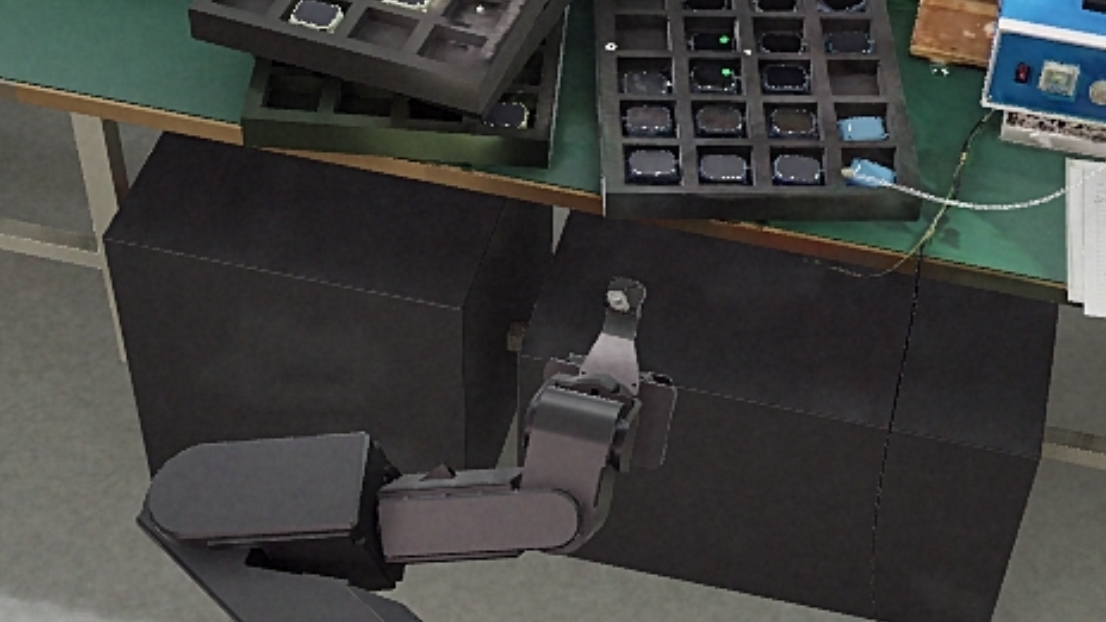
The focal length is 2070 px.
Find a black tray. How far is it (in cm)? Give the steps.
Position in the image: (623, 13)
Edges: (596, 92), (903, 92)
Span in the image = 903 - 596 = 307 px
Real span ≈ 31.9 cm
Distance = focal length · real span / span in the image = 2070 · 31.9 / 307 = 215.1 cm
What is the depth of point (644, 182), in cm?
205.9
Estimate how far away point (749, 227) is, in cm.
206.2
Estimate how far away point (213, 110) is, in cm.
211.6
